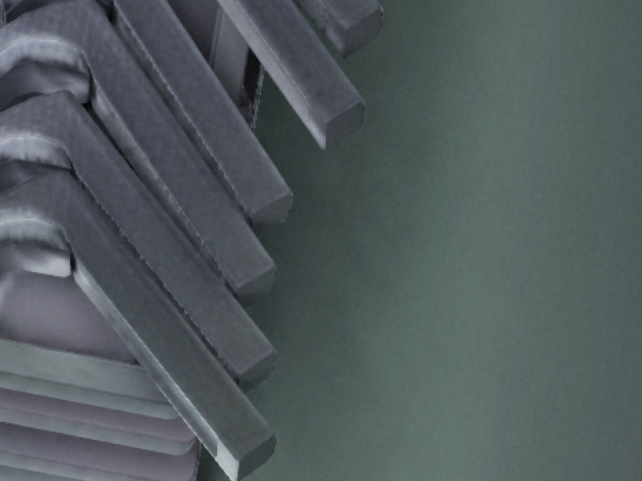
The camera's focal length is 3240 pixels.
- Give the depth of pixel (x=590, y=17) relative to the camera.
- 40.4 inches.
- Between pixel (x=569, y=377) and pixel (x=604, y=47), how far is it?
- 4.3 inches.
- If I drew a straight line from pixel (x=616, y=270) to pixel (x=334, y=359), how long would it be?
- 3.7 inches.
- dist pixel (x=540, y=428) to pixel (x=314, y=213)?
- 3.7 inches.
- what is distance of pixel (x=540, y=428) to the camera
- 38.7 inches.
